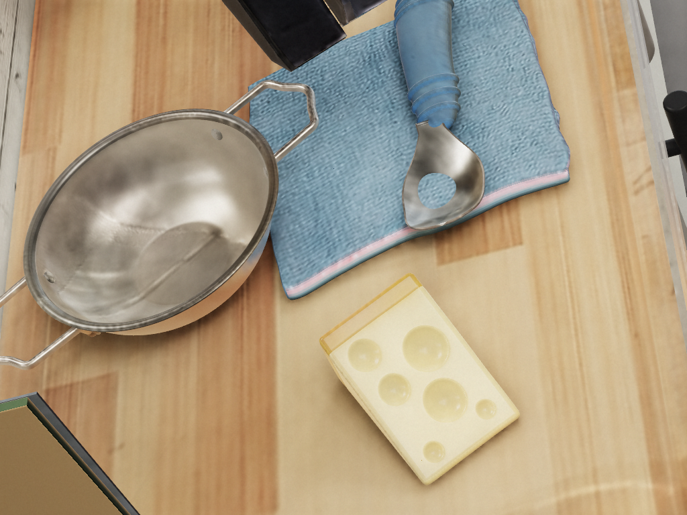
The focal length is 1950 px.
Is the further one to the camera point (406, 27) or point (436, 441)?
point (406, 27)

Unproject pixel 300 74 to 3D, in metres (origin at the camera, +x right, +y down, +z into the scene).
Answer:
(-0.016, -0.068, 0.725)

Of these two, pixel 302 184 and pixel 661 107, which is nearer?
pixel 302 184

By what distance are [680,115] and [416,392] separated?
27.5cm

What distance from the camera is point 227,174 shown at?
703 mm

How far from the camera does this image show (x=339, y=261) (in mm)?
663

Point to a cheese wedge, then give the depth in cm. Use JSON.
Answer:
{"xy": [417, 354], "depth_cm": 61.1}

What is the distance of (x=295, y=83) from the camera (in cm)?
69.2

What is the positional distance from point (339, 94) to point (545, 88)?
0.08 m

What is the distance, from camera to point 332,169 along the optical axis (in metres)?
0.69

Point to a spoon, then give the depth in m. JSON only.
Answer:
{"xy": [433, 91], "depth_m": 0.678}

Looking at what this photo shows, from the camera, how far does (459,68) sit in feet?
2.29

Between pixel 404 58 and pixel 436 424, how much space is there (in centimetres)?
15.2

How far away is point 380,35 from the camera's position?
721mm

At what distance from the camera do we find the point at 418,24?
0.70 metres

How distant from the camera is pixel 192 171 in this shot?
0.71 meters

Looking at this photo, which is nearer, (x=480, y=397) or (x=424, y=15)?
(x=480, y=397)

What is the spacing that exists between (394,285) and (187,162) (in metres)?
0.13

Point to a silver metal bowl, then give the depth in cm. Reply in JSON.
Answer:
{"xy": [151, 253], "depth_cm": 70.5}

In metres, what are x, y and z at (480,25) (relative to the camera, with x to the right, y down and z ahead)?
(0.049, -0.084, 0.704)
